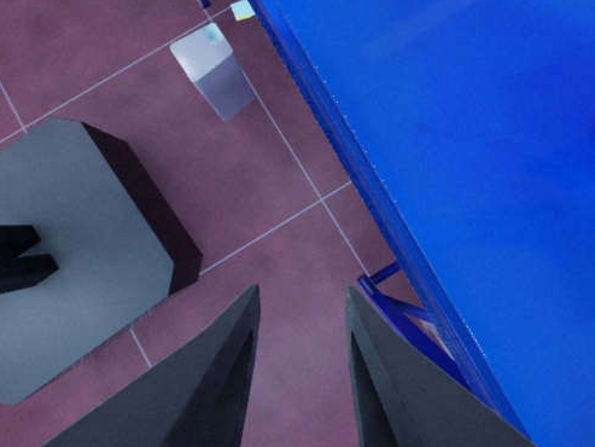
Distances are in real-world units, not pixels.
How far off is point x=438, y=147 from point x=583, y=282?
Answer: 14.4cm
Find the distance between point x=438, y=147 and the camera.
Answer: 22.0cm
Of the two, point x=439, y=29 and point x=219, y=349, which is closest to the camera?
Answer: point x=219, y=349
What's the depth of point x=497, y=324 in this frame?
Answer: 21.9cm
